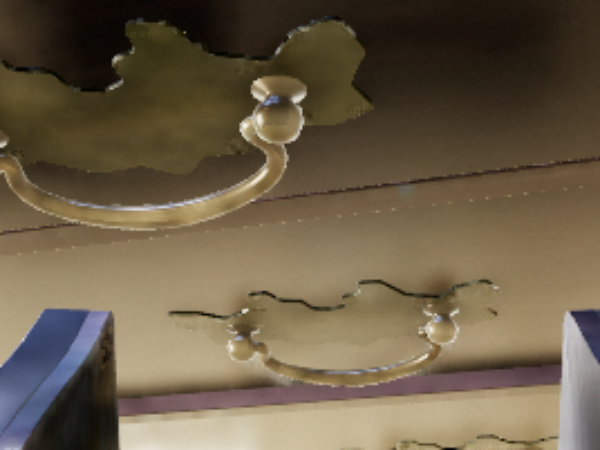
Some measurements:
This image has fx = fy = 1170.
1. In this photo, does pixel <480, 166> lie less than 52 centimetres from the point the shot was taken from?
Yes.
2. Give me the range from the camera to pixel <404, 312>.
34.1 centimetres.
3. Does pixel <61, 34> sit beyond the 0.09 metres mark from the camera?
Yes.
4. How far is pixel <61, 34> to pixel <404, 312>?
17.0 centimetres.
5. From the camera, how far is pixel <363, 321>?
35.0 centimetres.
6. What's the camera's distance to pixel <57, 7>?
19.1 centimetres.
